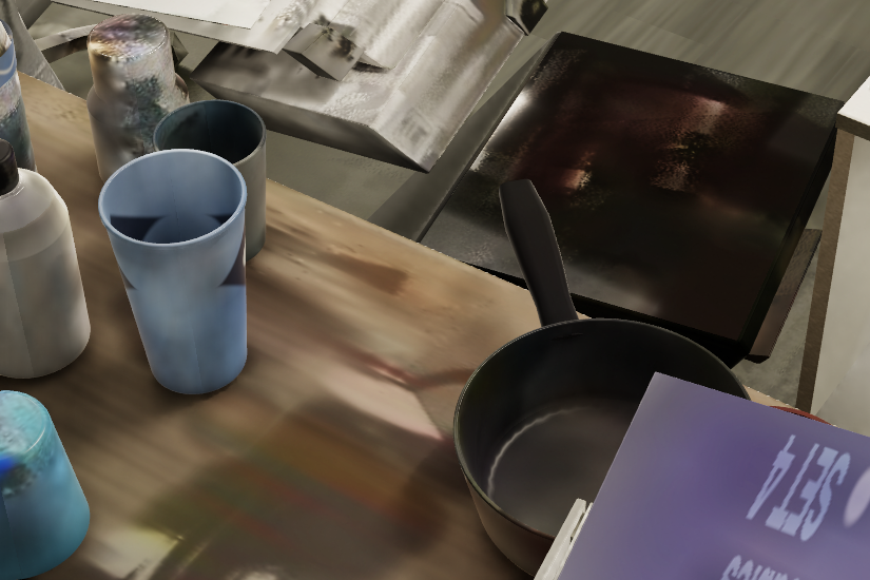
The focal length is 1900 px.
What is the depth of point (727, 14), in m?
2.791
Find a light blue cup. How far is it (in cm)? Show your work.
Position in the image: (189, 348)
Opposite edges: (172, 149), (172, 391)
Size in pixels = 391 - 149 = 242 px
Physical size ≈ 15.0 cm
Depth = focal length * physical size / size in pixels = 1900 * 15.0 / 242 = 117.8 cm
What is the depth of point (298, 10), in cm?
175.3
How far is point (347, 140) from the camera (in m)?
1.751
